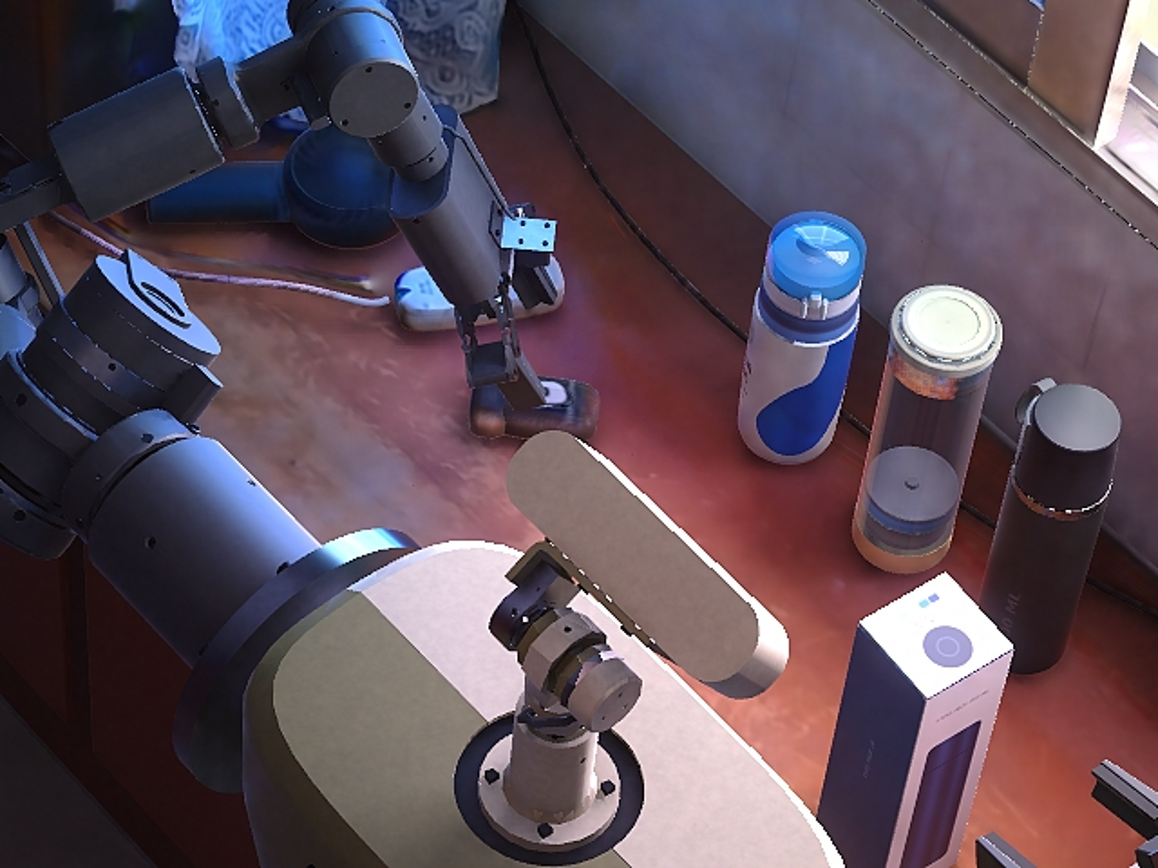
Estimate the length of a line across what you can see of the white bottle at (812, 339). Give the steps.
Actual size: about 7.2 cm
Edge pixels: (749, 328), (853, 347)
Apparent size = sqrt((853 - 749)^2 + (347 - 328)^2) = 106 px
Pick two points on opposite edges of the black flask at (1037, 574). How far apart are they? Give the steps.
Actual size: about 6.4 cm
Edge pixels: (988, 561), (1083, 586)
Apparent size = sqrt((1083 - 988)^2 + (586 - 561)^2) = 98 px
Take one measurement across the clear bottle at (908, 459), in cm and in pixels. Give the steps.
Actual size: about 6.6 cm
Edge pixels: (868, 451), (965, 472)
Apparent size = sqrt((965 - 868)^2 + (472 - 451)^2) = 99 px
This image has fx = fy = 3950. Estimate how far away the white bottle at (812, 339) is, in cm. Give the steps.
Distance from the camera = focal length * actual size / apparent size = 3950 * 7.2 / 106 = 268.3 cm
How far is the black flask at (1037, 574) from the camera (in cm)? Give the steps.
Distance from the camera = focal length * actual size / apparent size = 3950 * 6.4 / 98 = 258.0 cm
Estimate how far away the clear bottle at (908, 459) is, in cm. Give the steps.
Distance from the camera = focal length * actual size / apparent size = 3950 * 6.6 / 99 = 263.3 cm
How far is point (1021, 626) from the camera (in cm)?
260.6
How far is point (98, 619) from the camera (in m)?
3.085
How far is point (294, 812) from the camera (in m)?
1.898
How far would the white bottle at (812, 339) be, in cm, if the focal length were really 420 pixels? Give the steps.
Distance from the camera = focal length * actual size / apparent size = 420 * 7.2 / 106 = 28.5 cm
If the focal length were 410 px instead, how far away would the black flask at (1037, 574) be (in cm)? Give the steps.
Distance from the camera = focal length * actual size / apparent size = 410 * 6.4 / 98 = 26.8 cm
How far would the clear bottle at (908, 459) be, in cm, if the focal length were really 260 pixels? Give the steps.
Distance from the camera = focal length * actual size / apparent size = 260 * 6.6 / 99 = 17.3 cm
